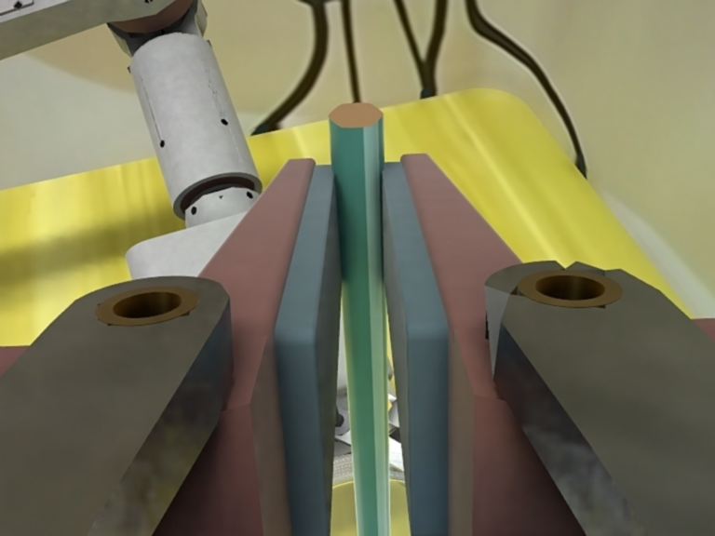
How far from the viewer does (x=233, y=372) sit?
45mm

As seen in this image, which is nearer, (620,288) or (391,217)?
(620,288)

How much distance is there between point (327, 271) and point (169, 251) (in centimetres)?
22.5

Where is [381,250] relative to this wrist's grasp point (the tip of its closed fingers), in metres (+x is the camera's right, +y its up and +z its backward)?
(0.003, -0.003, -0.001)

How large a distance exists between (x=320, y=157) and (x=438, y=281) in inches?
19.96

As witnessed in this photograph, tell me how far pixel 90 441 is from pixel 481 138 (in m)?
0.558

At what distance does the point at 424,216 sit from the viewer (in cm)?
7.7

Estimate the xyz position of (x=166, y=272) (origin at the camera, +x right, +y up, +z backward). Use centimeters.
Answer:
(-7.4, -0.2, -28.3)

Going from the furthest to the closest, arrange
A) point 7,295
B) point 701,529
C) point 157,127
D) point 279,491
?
point 7,295
point 157,127
point 279,491
point 701,529

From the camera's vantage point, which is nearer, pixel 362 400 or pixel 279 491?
pixel 279 491

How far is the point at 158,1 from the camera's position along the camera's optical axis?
31.7 cm

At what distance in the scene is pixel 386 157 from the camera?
556 millimetres

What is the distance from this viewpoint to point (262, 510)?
4.4cm

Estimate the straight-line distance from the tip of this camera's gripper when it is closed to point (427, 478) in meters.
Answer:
0.057

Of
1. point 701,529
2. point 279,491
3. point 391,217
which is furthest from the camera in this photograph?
point 391,217

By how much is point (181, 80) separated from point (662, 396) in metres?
0.314

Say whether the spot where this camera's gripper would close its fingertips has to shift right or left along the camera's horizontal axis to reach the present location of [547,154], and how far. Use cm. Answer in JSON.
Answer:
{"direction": "right", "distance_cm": 14.3}

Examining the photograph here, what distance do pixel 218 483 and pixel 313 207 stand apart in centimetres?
4.8

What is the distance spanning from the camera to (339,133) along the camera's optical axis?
3.79 inches

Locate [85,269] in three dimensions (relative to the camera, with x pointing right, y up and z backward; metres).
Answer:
(-0.182, -0.001, -0.491)

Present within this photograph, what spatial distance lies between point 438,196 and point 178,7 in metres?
0.285

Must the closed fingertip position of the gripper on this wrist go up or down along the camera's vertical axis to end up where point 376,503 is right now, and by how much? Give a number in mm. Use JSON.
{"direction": "down", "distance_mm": 55}

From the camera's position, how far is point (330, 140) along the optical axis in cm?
9.9

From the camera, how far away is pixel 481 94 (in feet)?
1.985

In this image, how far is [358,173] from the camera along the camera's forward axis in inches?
3.92

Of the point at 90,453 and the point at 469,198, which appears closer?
the point at 90,453

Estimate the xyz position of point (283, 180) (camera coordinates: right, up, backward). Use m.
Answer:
(-0.010, 0.011, -0.096)
